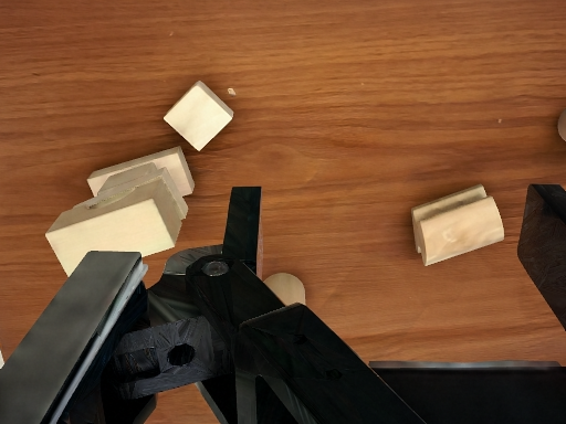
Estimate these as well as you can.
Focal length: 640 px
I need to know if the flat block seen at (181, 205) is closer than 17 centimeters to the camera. no
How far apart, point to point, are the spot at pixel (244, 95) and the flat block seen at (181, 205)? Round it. The direct distance between the spot at pixel (244, 95) and the flat block seen at (181, 205) works out to 8 centimeters.
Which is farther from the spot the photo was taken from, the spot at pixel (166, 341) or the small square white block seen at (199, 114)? Of the two, the spot at pixel (166, 341) and the small square white block seen at (199, 114), the farther is the small square white block seen at (199, 114).
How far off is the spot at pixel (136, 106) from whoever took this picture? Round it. Looking through the camera, the spot at pixel (136, 106) is about 40 centimeters away.
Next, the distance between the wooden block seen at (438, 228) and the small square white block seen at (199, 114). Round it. Measured in 3D, the distance from the wooden block seen at (438, 228) to the small square white block seen at (199, 114) is 16 centimeters.
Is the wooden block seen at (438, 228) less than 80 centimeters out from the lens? yes
